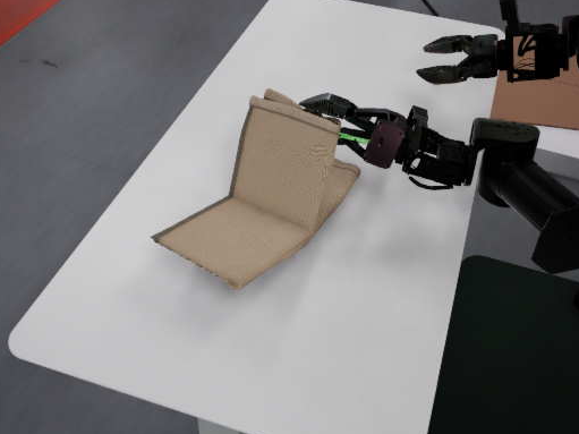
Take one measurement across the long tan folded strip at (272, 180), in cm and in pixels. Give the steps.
Physical span ≈ 30.7 cm
Edges: (208, 271), (321, 114)
Span in the image = √((321 - 208)² + (271 - 114)²) = 193 px
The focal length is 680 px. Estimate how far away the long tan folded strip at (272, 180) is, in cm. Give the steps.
Depth = focal length × physical span / span in the image = 680 × 30.7 / 193 = 108.2 cm
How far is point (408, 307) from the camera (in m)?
1.040
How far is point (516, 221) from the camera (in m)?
2.293
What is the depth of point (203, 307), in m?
1.026
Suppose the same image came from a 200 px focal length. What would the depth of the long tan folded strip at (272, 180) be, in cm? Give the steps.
Depth = focal length × physical span / span in the image = 200 × 30.7 / 193 = 31.8 cm
